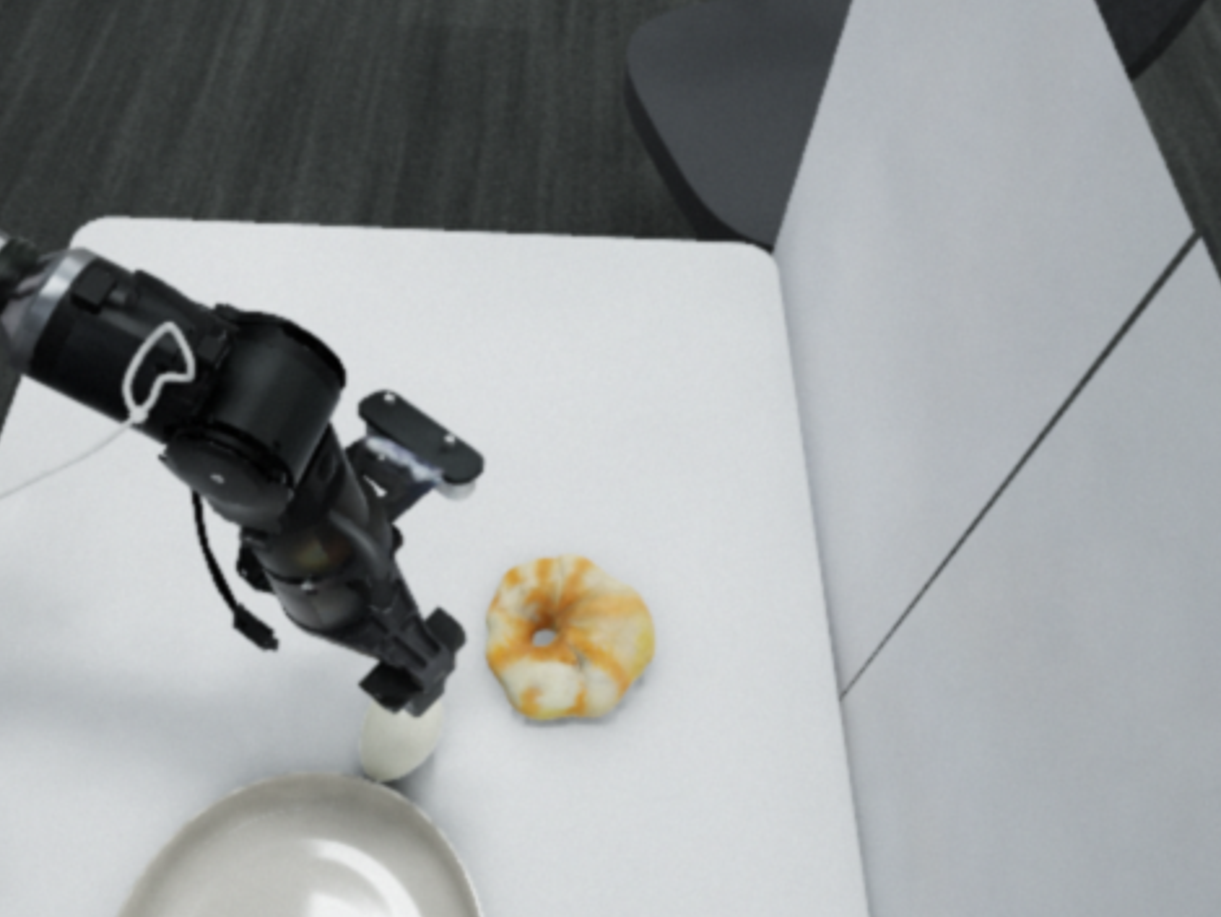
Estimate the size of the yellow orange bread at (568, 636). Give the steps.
Real size ~ 10.8 cm
Opposite edges: (488, 636), (654, 636)
Apparent size = 654 - 488 = 166 px
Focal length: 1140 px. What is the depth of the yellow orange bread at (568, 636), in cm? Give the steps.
Depth = focal length * real size / apparent size = 1140 * 10.8 / 166 = 74.2 cm
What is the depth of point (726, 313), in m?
0.928
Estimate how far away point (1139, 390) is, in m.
0.405
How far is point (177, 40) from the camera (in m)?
2.306
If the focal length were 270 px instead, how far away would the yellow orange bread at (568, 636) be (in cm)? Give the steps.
Depth = focal length * real size / apparent size = 270 * 10.8 / 166 = 17.6 cm
